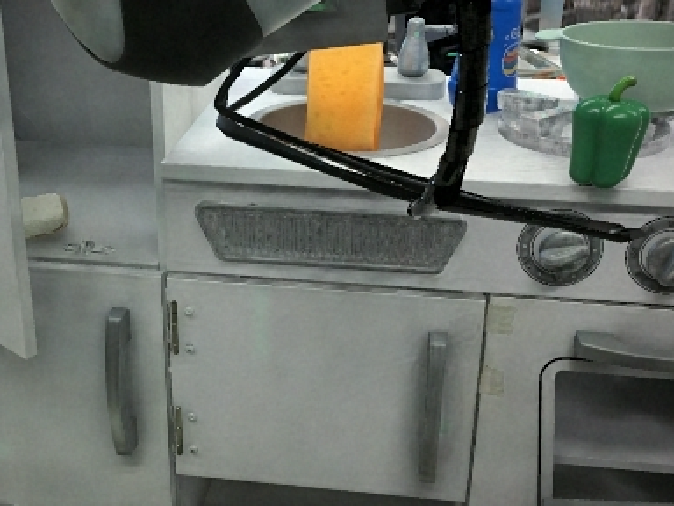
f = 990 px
How far off is the cabinet door at pixel column 279, row 404 from whoever took this picture? Answer: 77.9 cm
How far off is the green bell pepper at pixel column 601, row 139 from whoever took this picture? Answer: 65.4 cm
How far off is the spot at column 269, row 50 from whoever took this picture? Answer: 46.7 cm
How far off is the tap knob at pixel column 406, row 65 from whoever took this picture? Answer: 87.9 cm
How far off is the spot at column 618, row 329 from whoever took this picture? Answer: 72.5 cm
How far off is the spot at column 381, row 278 from whoever took this picture? Answer: 72.7 cm
How far into the scene is the spot at column 627, row 62, counting from the camera? Answer: 70.2 cm
